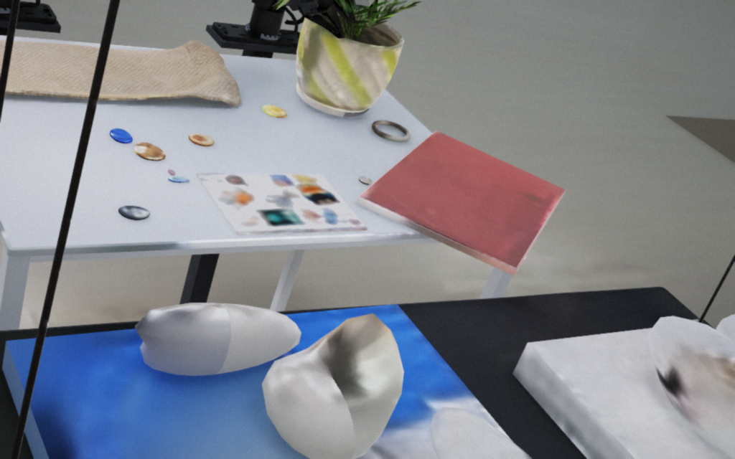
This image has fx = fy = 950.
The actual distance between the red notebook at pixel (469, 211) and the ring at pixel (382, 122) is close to 1.0 ft.
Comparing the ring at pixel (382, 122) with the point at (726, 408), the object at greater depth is the ring at pixel (382, 122).
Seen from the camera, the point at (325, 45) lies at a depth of 5.3 ft.
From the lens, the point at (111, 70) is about 5.1 ft away.
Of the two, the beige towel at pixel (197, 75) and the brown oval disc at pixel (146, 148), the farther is the beige towel.
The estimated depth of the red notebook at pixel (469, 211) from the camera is 4.9 ft.
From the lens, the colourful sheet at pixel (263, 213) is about 4.4 ft away.
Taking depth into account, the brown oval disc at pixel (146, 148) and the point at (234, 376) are 1.6 ft apart.
